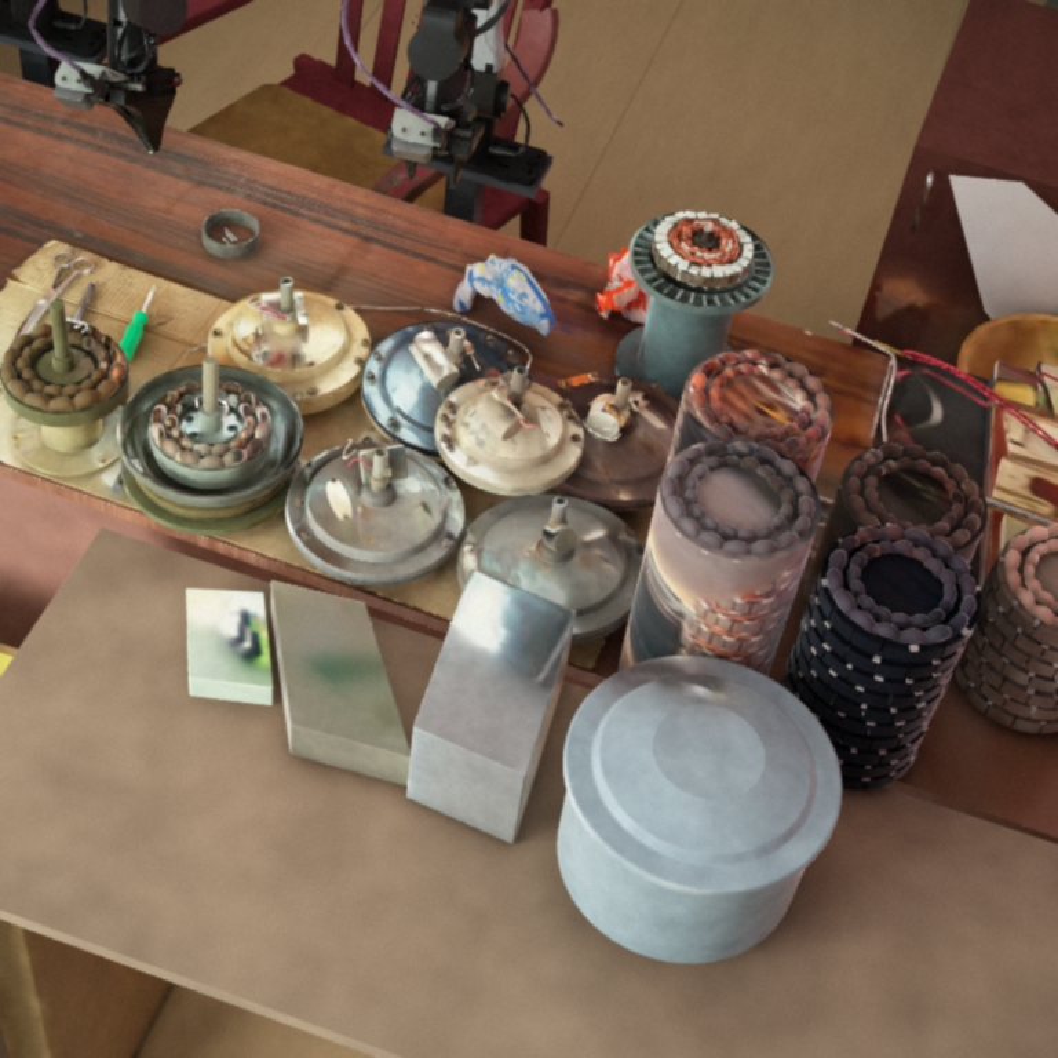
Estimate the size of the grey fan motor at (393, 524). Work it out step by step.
Real size ≈ 18.9 cm
Endpoints: (298, 472), (450, 555)
Apparent size = √((450 − 298)² + (555 − 472)²) = 173 px
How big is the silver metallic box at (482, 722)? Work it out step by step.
Real size ≈ 22.9 cm
Endpoints: (453, 818), (523, 589)
Apparent size = √((523 − 453)² + (818 − 589)²) = 239 px
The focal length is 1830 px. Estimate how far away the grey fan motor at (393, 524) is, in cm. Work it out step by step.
Distance from the camera = focal length × real size / apparent size = 1830 × 18.9 / 173 = 199.9 cm
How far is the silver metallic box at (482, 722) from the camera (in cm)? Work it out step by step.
Distance from the camera = focal length × real size / apparent size = 1830 × 22.9 / 239 = 175.3 cm
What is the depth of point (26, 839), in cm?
167.8
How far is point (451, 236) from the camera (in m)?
2.295
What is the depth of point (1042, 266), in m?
2.638
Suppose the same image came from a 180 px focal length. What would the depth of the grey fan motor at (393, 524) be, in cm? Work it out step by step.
Distance from the camera = focal length × real size / apparent size = 180 × 18.9 / 173 = 19.7 cm
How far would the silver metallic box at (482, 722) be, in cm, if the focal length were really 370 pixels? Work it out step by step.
Distance from the camera = focal length × real size / apparent size = 370 × 22.9 / 239 = 35.5 cm
